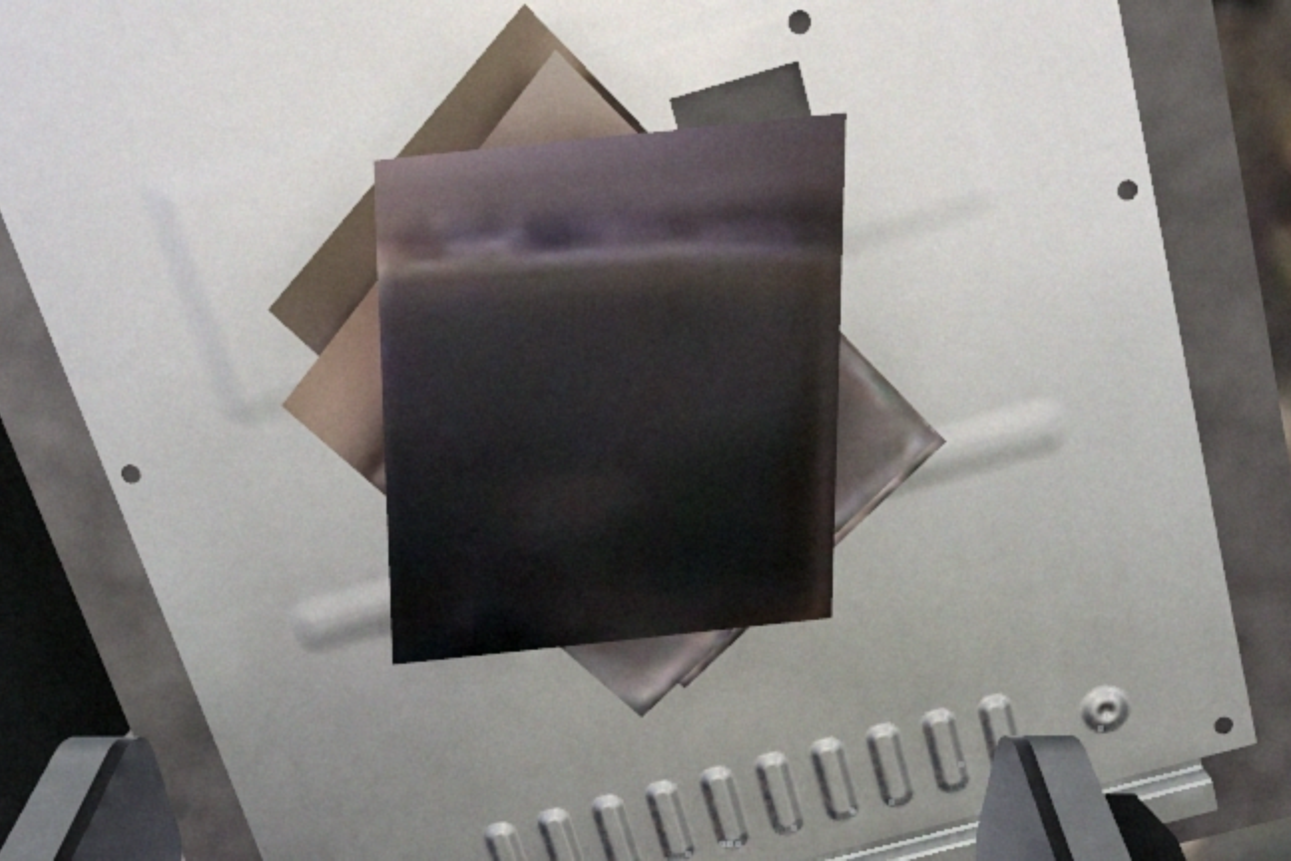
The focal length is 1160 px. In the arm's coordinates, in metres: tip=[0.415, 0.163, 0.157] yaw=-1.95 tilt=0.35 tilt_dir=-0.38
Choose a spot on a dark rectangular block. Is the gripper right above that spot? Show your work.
Dark rectangular block: at (588, 479)
Spot straight below the gripper: (601, 554)
Gap right in the image: about -0.002 m
Gap up in the image: about 0.012 m
Image right, in the arm's axes = (cos(yaw), sin(yaw)) = (cos(-1.95), sin(-1.95)) = (-0.370, -0.929)
Image up, in the arm's axes = (-sin(yaw), cos(yaw)) = (0.929, -0.370)
Move = gap right * image right + gap up * image up = -0.002 * (-0.370, -0.929) + 0.012 * (0.929, -0.370) = (0.012, -0.003) m
Target = tip + move = (0.415, 0.163) + (0.012, -0.003) = (0.427, 0.160) m
Distance to move = sqrt(0.012^2 + (-0.003)^2) = 0.012 m
Lined up (within 0.02 m)? 0.012 < 0.02, so yes
